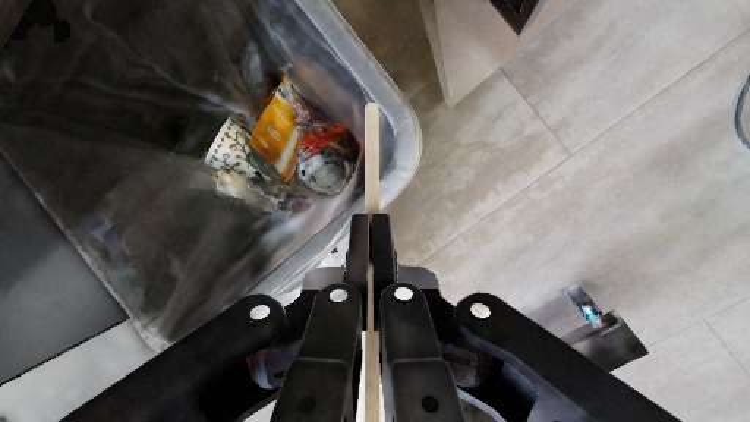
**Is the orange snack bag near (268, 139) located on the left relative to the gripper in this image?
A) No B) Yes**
B) Yes

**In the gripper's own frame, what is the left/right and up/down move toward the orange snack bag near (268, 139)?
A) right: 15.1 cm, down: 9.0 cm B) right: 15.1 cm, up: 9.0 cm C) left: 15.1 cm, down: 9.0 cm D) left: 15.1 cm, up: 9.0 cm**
C) left: 15.1 cm, down: 9.0 cm

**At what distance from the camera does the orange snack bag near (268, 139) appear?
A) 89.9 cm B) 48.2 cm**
B) 48.2 cm

